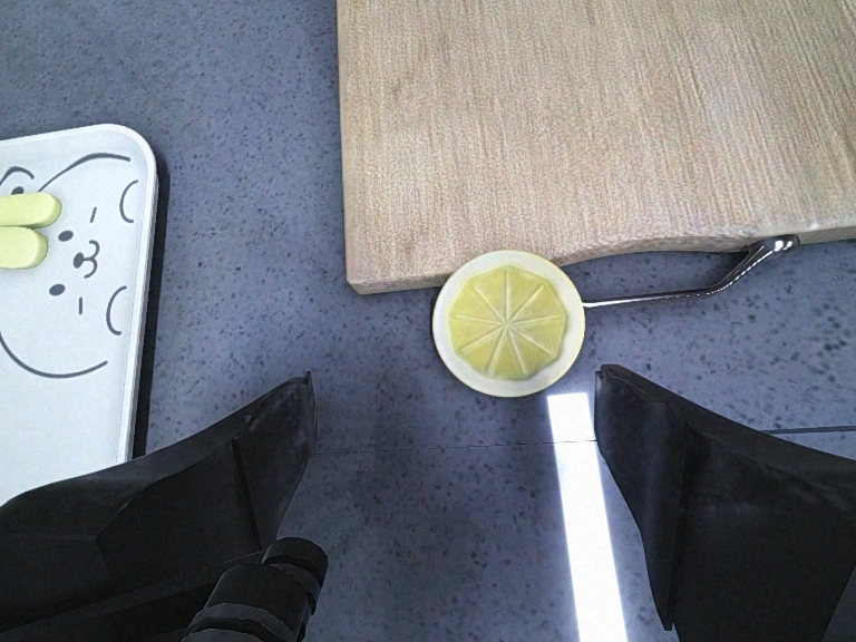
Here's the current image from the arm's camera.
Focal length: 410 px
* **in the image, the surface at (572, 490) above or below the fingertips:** below
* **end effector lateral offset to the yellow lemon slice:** 3.3 centimetres to the right
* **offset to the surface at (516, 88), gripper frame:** 2.6 centimetres to the right / 9.0 centimetres up / 10.6 centimetres forward
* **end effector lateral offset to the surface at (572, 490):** 4.6 centimetres to the right
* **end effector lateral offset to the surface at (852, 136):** 15.1 centimetres to the right
